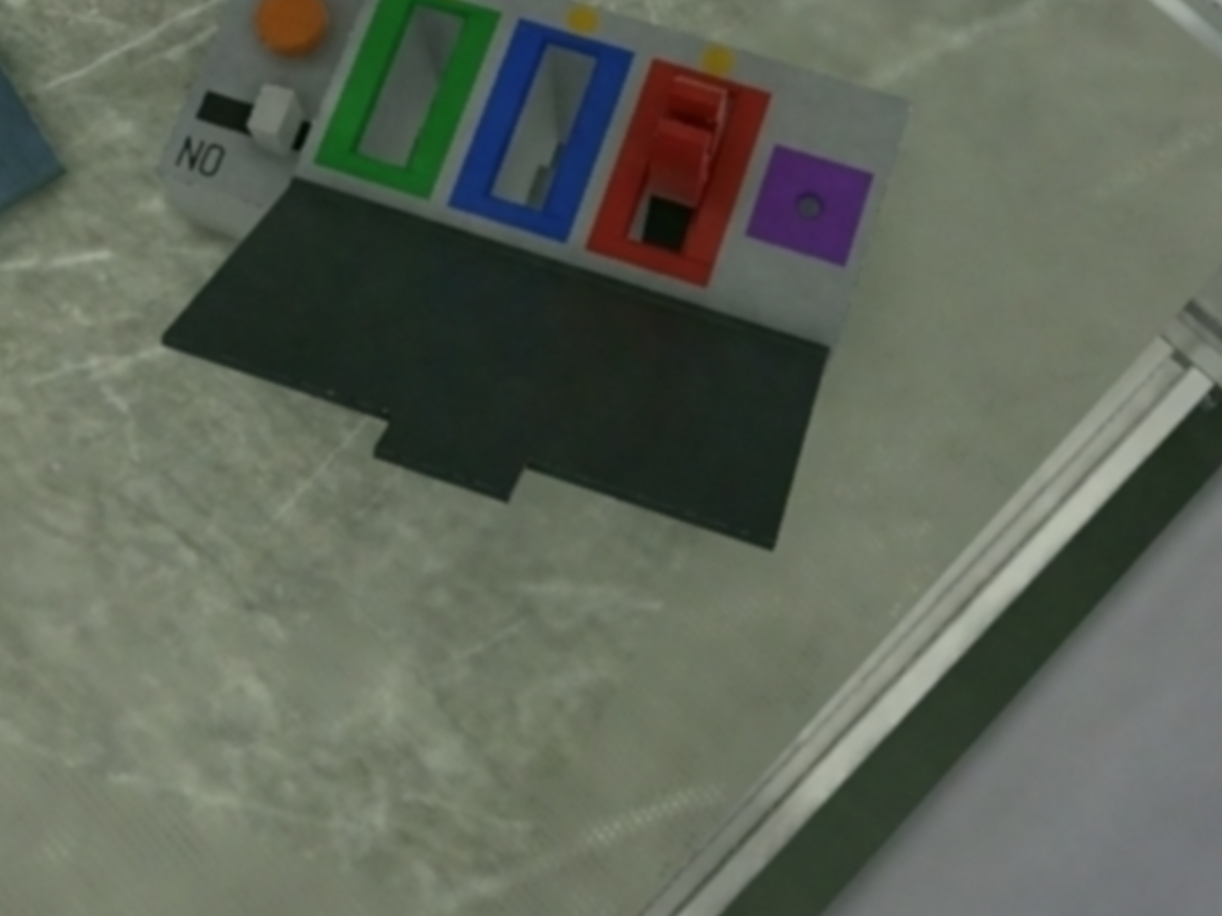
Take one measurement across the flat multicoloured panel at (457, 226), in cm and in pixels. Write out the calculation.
Physical span ≈ 25.3 cm
Edges: (168, 141), (839, 340)
Apparent span = sqrt((839 - 168)^2 + (340 - 141)^2) = 700 px
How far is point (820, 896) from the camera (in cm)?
131.1
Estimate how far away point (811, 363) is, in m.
0.543
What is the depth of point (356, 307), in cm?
52.6
